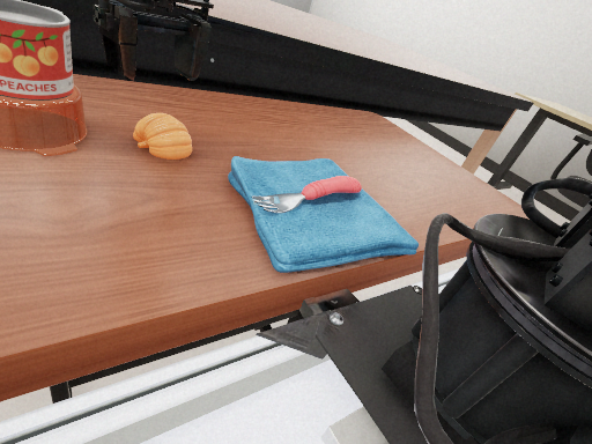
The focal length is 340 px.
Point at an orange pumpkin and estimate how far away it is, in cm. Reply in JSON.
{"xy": [153, 127], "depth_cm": 31.8}
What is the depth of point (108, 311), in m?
0.184
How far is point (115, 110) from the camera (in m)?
0.378
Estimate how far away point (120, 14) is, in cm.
24.3
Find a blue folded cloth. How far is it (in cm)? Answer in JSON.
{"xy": [295, 249], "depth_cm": 25.6}
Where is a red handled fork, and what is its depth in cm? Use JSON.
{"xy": [315, 186], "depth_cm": 31.3}
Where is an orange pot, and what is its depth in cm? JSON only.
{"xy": [38, 119], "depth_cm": 26.5}
